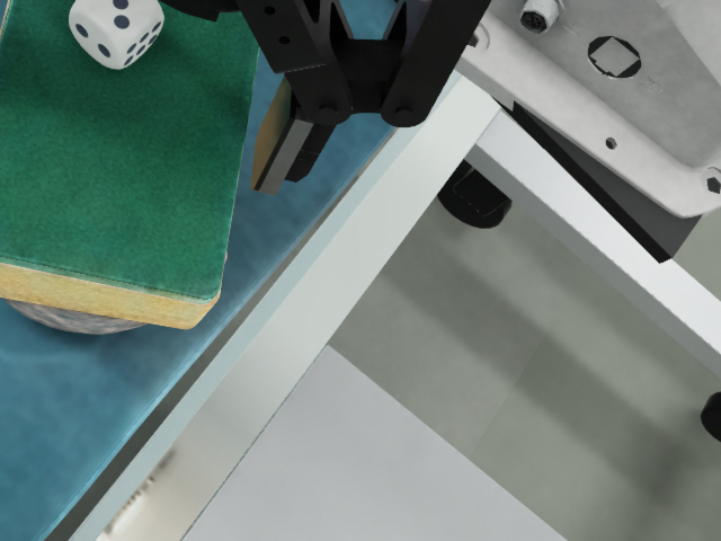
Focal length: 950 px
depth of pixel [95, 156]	24.1 cm
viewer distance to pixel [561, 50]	40.9 cm
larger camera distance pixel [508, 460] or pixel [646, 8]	pixel [508, 460]
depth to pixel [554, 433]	121.1 cm
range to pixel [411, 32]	21.7 cm
